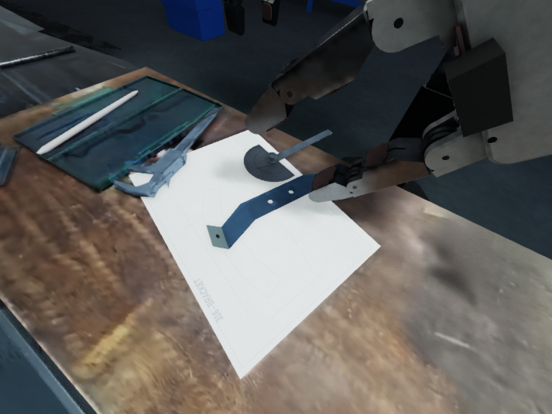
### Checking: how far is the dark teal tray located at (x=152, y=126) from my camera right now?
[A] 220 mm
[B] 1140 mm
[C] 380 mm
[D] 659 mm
[C]

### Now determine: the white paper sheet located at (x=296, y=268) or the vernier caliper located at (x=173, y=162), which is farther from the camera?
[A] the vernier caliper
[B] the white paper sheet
[A]

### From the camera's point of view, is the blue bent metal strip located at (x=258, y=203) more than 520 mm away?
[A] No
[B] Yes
[A]

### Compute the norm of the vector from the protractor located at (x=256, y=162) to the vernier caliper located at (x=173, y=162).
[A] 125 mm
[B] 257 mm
[A]

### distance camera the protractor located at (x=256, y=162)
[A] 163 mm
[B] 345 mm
[B]

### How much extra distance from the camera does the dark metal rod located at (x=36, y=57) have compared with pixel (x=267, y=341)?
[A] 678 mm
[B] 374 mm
[B]

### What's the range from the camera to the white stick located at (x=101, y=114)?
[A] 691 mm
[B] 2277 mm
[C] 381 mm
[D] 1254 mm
[C]

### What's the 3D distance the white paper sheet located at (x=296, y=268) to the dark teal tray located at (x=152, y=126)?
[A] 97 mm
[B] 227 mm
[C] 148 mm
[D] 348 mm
[D]

